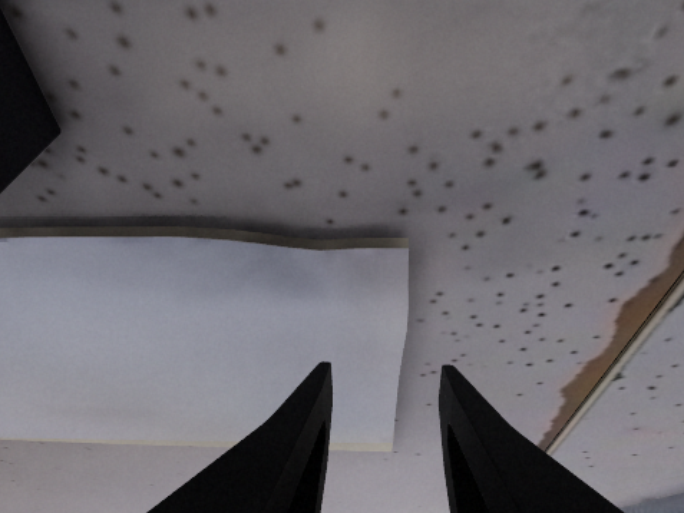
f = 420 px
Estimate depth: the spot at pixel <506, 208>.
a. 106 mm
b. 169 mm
a.
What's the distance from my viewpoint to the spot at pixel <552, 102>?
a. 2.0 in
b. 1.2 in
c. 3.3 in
c.
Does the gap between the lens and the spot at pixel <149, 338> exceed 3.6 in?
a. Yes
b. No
a.
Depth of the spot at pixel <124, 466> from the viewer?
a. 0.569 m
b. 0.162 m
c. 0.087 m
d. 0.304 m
d.
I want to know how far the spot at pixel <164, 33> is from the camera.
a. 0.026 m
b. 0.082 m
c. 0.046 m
b.
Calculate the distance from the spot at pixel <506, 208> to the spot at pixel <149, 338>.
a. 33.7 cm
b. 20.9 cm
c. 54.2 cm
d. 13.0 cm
d.
